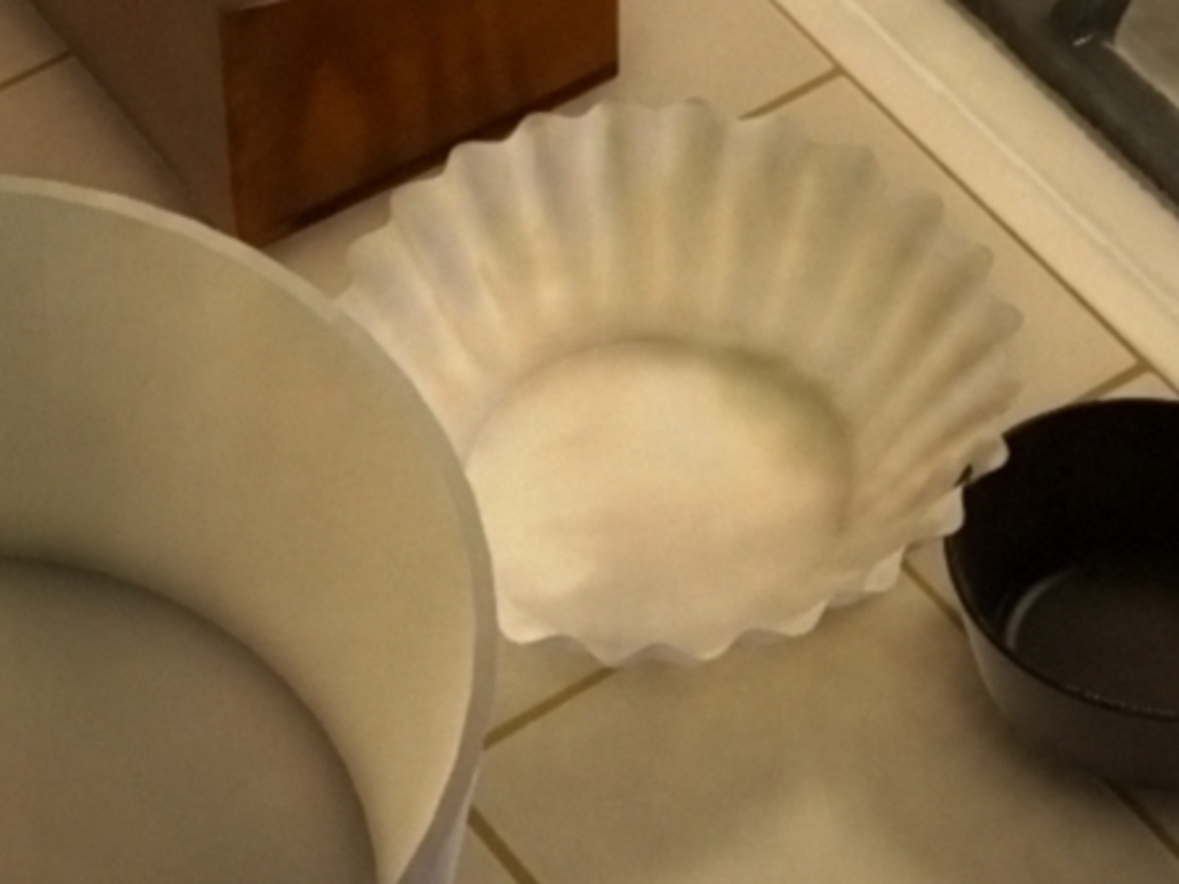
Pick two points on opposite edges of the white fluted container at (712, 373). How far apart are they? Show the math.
Actual size ≈ 12.3 cm
Edge pixels: (580, 116), (832, 608)
Size in pixels = sqrt((832 - 580)^2 + (608 - 116)^2) = 553 px
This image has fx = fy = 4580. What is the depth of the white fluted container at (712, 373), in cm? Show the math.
Distance from the camera = focal length * actual size / size in pixels = 4580 * 12.3 / 553 = 101.9 cm
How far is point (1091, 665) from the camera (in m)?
0.953
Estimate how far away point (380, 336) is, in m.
0.979
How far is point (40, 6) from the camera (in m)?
1.096
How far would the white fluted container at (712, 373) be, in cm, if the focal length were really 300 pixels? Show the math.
Distance from the camera = focal length * actual size / size in pixels = 300 * 12.3 / 553 = 6.7 cm
